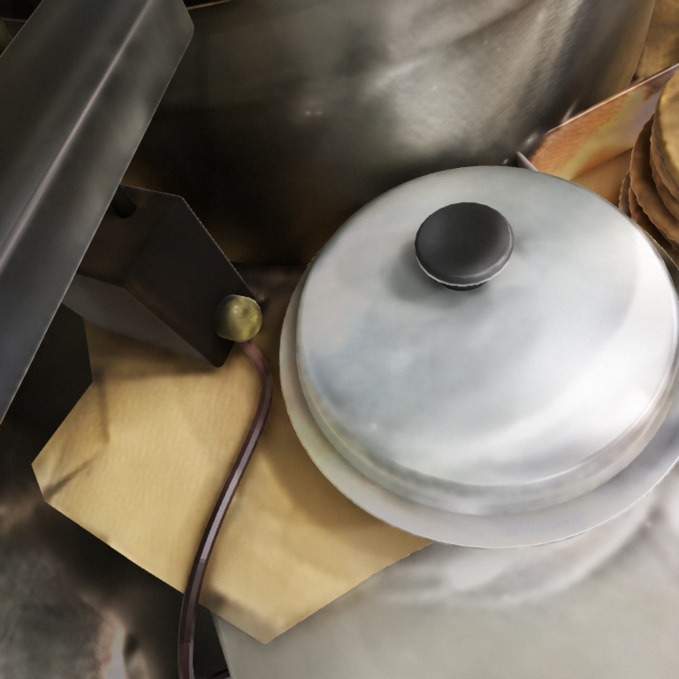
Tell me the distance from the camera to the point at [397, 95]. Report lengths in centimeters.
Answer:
20.5cm
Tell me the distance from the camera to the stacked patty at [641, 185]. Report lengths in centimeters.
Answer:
23.3cm
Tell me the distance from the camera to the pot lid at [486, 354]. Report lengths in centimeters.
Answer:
18.1cm
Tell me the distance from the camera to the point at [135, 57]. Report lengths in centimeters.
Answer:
11.4cm
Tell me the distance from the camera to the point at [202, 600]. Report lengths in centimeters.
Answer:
23.1cm
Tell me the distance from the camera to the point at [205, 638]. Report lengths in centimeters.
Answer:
77.0cm
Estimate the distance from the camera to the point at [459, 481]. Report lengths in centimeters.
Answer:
17.1cm
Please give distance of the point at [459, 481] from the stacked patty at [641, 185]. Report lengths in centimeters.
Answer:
16.7cm
